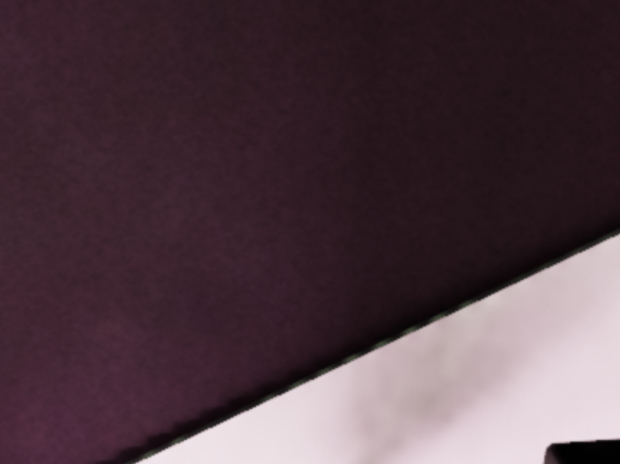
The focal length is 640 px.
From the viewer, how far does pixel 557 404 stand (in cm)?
17.8

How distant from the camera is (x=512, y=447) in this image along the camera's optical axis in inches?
7.05

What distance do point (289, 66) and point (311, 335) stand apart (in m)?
0.077

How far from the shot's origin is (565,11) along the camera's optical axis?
181 mm

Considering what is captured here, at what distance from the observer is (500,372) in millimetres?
178

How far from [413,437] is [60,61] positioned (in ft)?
0.475

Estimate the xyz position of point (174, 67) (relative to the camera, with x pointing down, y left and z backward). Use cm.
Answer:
(-4.6, 3.8, -18.3)

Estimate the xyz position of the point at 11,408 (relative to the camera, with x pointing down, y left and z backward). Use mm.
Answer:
(51, 86, -188)

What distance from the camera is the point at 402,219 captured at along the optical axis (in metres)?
0.184

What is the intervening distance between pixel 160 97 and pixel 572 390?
142 millimetres

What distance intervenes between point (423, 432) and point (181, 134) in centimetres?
10.8

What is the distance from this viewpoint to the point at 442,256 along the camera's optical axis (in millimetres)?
184

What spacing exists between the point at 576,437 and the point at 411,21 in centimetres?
12.6

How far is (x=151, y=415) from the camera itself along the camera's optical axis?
0.187 m

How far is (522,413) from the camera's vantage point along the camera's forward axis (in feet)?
0.586

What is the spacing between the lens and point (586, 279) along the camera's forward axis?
0.177 meters

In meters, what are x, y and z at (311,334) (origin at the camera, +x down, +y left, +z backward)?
(0.030, -0.001, -0.185)

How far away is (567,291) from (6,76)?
0.552 feet
